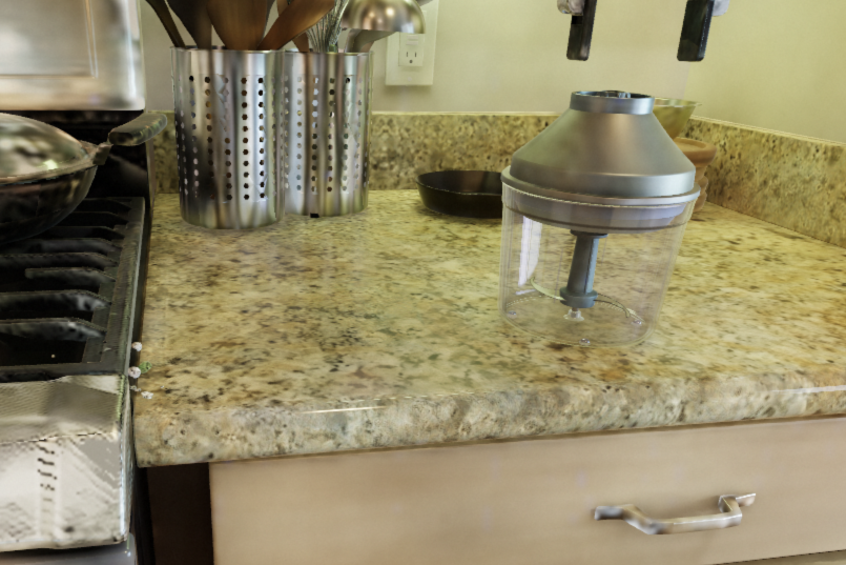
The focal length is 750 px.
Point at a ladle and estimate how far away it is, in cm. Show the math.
Location: (377, 11)
Edges: (340, 24), (418, 4)
Span in the image = sqrt((418 - 340)^2 + (24 - 4)^2) = 81 px
Actual span ≈ 7.8 cm
Distance = focal length * actual span / span in the image = 750 * 7.8 / 81 = 72.2 cm
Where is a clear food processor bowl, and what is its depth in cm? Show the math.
Location: (552, 280)
Edges: (500, 261), (671, 275)
Span in the image = sqrt((671 - 500)^2 + (275 - 261)^2) = 172 px
Actual span ≈ 11.9 cm
Distance = focal length * actual span / span in the image = 750 * 11.9 / 172 = 51.9 cm
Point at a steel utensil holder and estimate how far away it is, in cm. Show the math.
Location: (325, 201)
Edges: (328, 52), (328, 216)
Span in the image = 216 - 52 = 164 px
Actual span ≈ 17.7 cm
Distance = focal length * actual span / span in the image = 750 * 17.7 / 164 = 80.9 cm
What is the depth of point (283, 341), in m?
0.544
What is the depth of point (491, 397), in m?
0.475
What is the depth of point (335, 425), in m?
0.455
